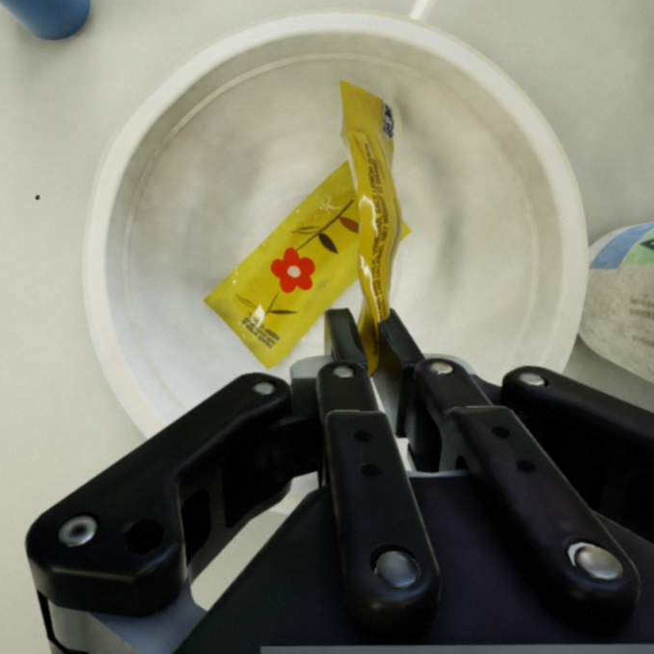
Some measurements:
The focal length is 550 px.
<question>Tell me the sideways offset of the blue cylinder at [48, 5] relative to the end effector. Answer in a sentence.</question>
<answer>The side-to-side move that centers the gripper on the blue cylinder at [48, 5] is 3.9 in left.</answer>
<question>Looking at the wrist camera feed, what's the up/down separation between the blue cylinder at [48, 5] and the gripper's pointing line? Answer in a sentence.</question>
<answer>In the end effector frame, the vertical misalignment between the approach axis and the blue cylinder at [48, 5] is 3.8 in up.</answer>
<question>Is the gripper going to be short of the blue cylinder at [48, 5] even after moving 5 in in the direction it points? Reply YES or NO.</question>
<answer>NO</answer>
